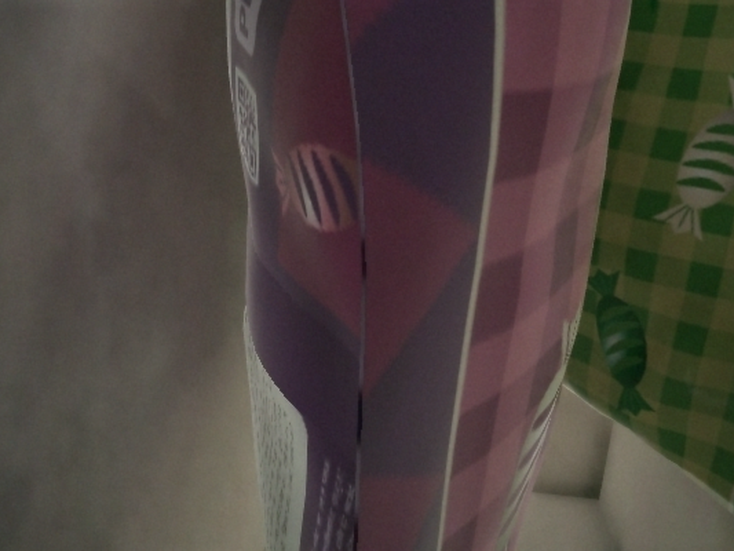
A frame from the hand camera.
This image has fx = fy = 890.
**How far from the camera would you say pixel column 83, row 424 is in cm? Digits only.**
12.5

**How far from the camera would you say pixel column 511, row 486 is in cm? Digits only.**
7.8

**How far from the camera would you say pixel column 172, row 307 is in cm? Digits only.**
15.9

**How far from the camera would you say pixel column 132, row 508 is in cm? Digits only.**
14.4

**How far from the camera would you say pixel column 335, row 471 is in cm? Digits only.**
10.0

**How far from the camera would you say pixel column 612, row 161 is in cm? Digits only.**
17.5

